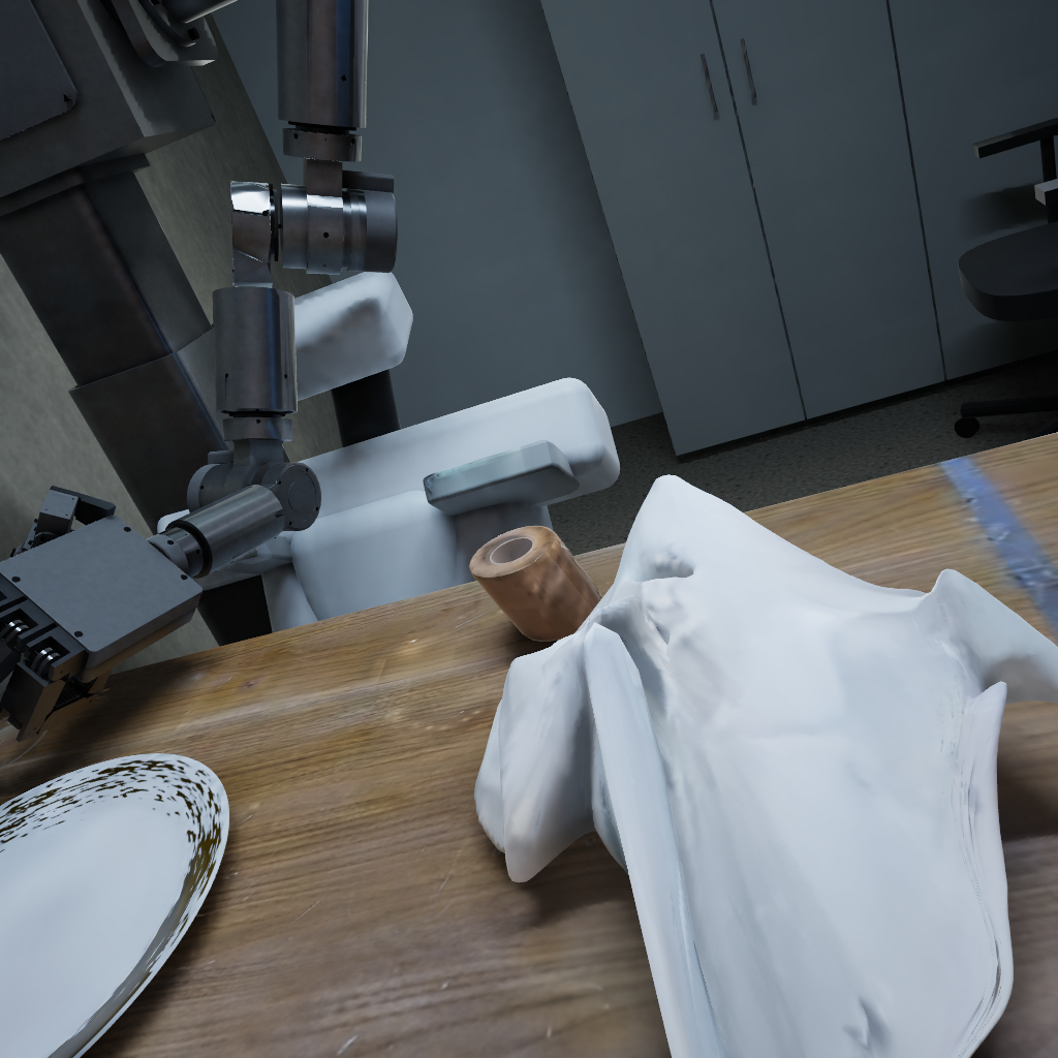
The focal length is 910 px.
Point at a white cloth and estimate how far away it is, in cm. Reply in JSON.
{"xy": [792, 921], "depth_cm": 28.0}
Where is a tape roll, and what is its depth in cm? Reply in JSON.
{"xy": [545, 585], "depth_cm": 53.4}
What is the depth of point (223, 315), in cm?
81.1
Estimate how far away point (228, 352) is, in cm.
81.0
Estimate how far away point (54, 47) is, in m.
0.804
